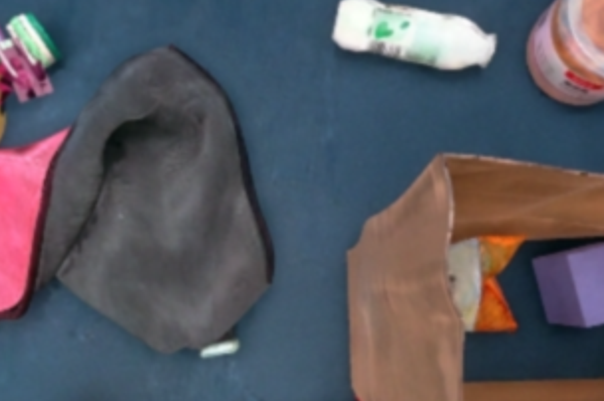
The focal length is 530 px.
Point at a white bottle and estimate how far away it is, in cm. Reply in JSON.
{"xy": [412, 38], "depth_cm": 38.4}
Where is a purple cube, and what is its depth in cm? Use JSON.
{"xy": [587, 270], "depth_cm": 35.1}
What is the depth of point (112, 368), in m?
0.417
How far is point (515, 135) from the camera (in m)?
0.411
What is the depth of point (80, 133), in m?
0.373
